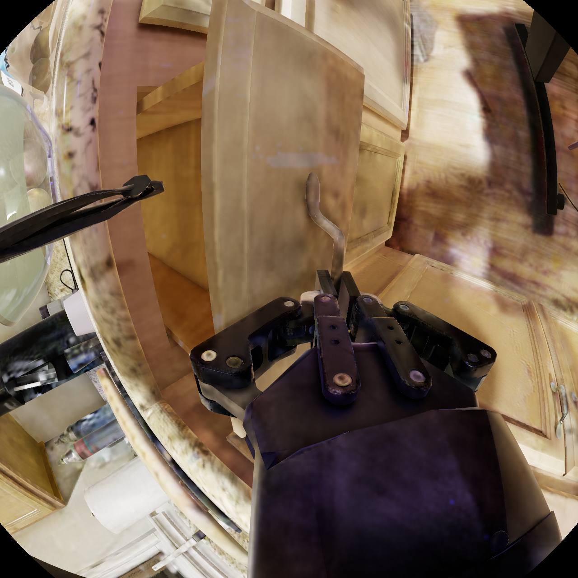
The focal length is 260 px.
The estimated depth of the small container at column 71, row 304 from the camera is 37.5 cm.
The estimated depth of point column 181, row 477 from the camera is 26.5 cm.
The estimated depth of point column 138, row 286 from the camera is 22.2 cm.
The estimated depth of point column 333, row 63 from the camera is 11.1 cm.
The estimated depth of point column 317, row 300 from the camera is 12.1 cm.
